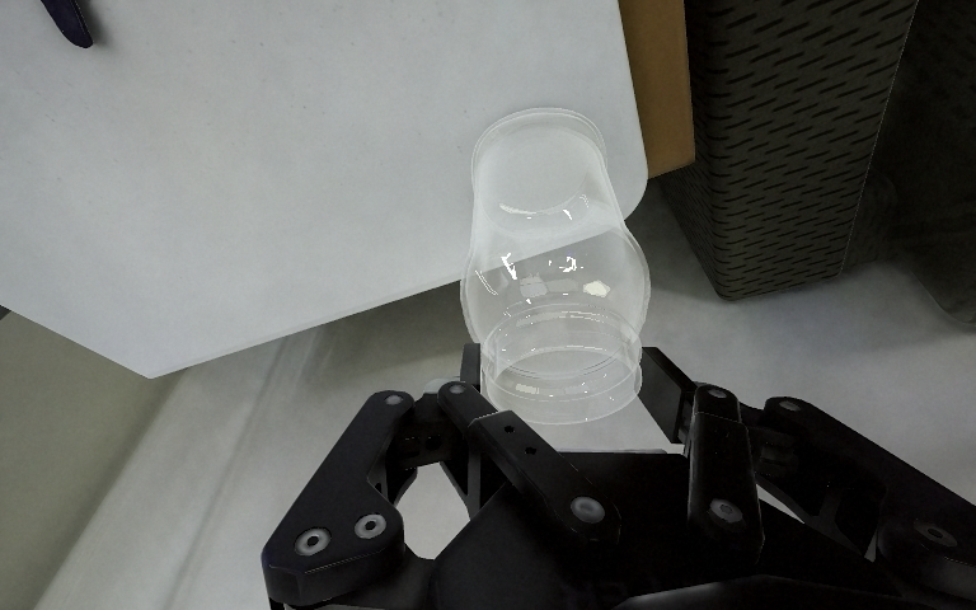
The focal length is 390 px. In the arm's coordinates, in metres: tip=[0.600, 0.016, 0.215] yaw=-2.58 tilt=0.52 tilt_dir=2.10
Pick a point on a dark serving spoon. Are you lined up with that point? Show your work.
Dark serving spoon: at (62, 15)
Spot straight below the gripper: (537, 183)
Offset right in the image ~ -0.253 m
Offset up in the image ~ 0.090 m
Image right, in the arm's axes = (cos(yaw), sin(yaw)) = (cos(-2.58), sin(-2.58)) = (-0.846, -0.533)
Image up, in the arm's axes = (-sin(yaw), cos(yaw)) = (0.533, -0.846)
Move = offset right * image right + offset up * image up = -0.253 * (-0.846, -0.533) + 0.090 * (0.533, -0.846) = (0.262, 0.059) m
Target = tip + move = (0.600, 0.016) + (0.262, 0.059) = (0.862, 0.075) m
Distance to move = sqrt(0.262**2 + 0.059**2) = 0.269 m
Lined up (within 0.02 m)? 0.269 >= 0.02, so no
